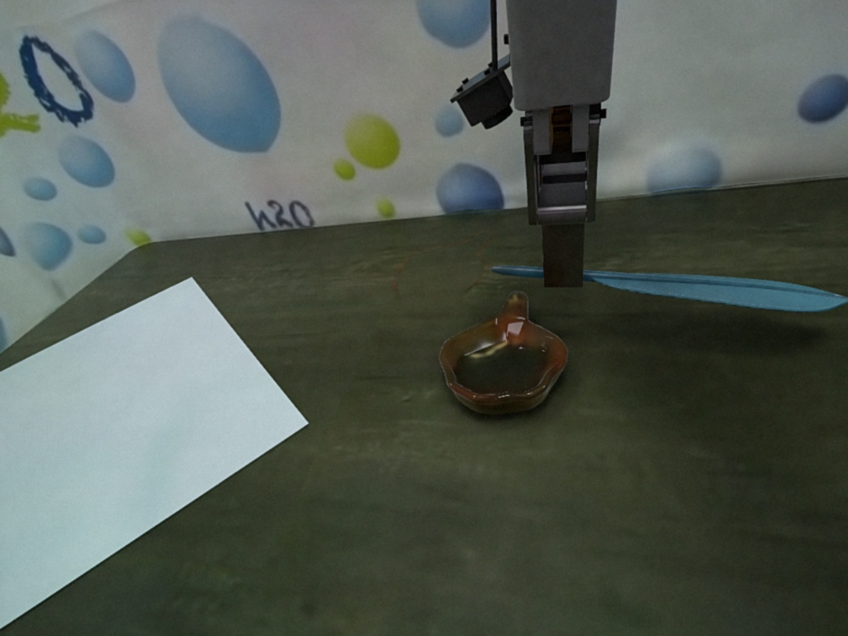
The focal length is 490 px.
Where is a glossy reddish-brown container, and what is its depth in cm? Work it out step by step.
Pixel: (479, 354)
Opposite edges: (457, 398), (548, 331)
Apparent span = sqrt((548 - 457)**2 + (398 - 331)**2) = 113 px
Real span ~ 7.3 cm
Distance = focal length * real span / apparent span = 490 * 7.3 / 113 = 31.7 cm
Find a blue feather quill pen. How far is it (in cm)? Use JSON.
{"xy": [744, 296], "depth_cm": 27.5}
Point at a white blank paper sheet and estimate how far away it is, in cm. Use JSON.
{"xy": [136, 383], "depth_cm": 39.6}
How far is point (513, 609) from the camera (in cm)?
20.9
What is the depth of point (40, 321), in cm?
52.7
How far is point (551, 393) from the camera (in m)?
0.297
